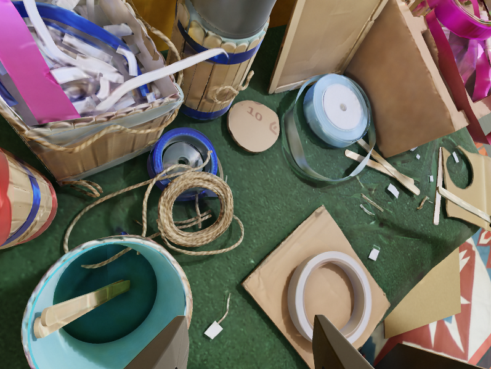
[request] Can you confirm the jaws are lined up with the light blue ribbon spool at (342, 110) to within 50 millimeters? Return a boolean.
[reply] false
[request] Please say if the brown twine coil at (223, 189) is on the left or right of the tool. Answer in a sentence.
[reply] Measured against the claw, the brown twine coil at (223, 189) lies left.
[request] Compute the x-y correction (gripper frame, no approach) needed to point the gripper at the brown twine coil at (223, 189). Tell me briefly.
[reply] Go 27 millimeters to the left and 26 millimeters down.
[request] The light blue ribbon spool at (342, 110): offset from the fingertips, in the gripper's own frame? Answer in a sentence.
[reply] Shift 110 millimeters to the right, 26 millimeters up and 321 millimeters forward.
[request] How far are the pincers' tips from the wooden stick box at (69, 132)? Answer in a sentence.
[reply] Right now, the wooden stick box at (69, 132) is 146 millimeters from the gripper tips.
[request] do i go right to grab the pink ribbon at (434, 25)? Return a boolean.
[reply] true
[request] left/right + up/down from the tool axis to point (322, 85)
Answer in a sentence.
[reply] The end effector points straight at point (322, 85) after shifting 81 millimeters to the right and 55 millimeters up.
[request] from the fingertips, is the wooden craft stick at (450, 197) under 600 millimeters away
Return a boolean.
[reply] true
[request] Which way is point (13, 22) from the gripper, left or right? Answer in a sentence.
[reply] The side of the gripper that point (13, 22) is on is the left.
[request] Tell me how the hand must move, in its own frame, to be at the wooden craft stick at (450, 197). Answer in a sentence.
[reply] Move 217 millimeters to the right, 58 millimeters down and 239 millimeters forward.
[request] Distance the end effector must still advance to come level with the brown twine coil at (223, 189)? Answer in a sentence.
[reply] The gripper's remaining advance to be level with the brown twine coil at (223, 189) is 186 millimeters.
